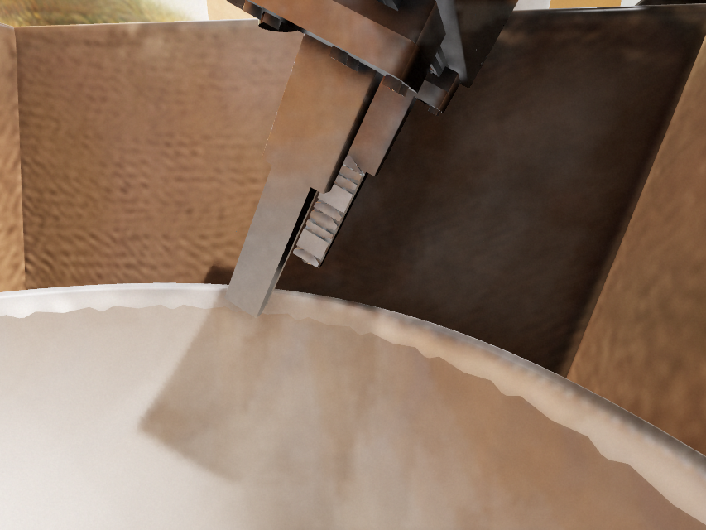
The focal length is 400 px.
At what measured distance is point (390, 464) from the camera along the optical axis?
0.412 ft

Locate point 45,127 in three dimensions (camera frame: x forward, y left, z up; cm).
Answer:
(24.0, 18.6, 8.3)

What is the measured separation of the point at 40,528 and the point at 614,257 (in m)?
0.248

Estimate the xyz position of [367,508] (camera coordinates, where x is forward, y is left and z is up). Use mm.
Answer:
(124, -5, -76)

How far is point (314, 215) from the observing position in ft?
0.516

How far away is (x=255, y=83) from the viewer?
218 mm

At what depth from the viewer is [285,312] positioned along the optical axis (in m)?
0.152

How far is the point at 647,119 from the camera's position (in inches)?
7.29

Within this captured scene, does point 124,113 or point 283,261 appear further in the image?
point 124,113

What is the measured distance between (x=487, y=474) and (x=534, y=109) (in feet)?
0.546

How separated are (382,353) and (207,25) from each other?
0.674 feet

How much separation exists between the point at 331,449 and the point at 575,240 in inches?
5.67

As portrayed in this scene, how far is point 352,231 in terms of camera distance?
0.207 metres

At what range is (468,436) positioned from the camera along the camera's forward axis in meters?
0.112

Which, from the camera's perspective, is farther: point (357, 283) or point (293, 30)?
point (357, 283)

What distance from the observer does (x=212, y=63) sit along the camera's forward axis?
222 mm

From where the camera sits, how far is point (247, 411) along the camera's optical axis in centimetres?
15.2

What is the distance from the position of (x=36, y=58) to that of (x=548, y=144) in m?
0.296

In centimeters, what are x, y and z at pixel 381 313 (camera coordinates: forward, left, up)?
(13.5, -1.0, -1.7)

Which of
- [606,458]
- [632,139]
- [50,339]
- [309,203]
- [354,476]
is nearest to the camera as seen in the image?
[606,458]

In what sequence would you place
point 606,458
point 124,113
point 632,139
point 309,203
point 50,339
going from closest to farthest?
point 606,458, point 309,203, point 50,339, point 632,139, point 124,113

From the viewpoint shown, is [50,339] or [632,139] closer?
[50,339]

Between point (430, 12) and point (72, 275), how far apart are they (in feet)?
0.847
